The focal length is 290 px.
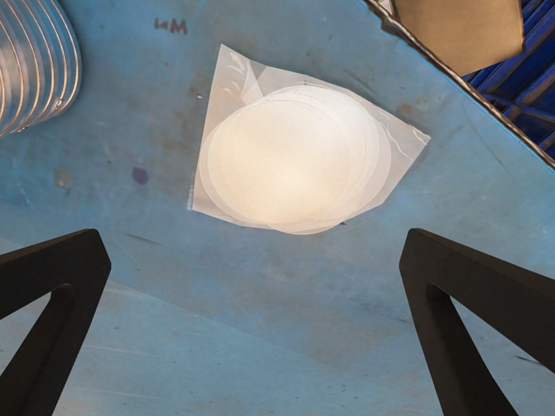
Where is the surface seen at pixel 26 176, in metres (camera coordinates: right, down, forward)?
(-0.143, -0.018, 0.165)

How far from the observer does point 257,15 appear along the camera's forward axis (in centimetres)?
12.4

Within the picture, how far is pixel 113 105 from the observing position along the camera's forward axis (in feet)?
0.47

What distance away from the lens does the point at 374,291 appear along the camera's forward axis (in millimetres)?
213

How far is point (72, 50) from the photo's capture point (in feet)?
0.42

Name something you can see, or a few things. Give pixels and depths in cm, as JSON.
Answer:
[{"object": "thin round discs", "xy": [296, 146], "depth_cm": 13.9}]

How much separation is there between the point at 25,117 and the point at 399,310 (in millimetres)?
252

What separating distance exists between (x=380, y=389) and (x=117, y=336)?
252 mm

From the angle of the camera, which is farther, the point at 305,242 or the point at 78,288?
the point at 305,242

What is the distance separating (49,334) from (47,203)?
0.476ft

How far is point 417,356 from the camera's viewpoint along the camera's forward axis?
10.07 inches

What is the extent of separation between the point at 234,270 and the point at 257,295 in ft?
0.10

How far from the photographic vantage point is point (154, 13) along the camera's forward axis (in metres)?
0.12

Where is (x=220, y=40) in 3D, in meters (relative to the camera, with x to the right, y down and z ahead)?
(-0.025, -0.075, 0.129)

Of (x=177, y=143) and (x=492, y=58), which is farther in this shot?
(x=492, y=58)

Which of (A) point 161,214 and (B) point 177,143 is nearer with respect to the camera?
(B) point 177,143

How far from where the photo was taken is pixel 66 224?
0.18m

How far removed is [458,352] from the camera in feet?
0.20
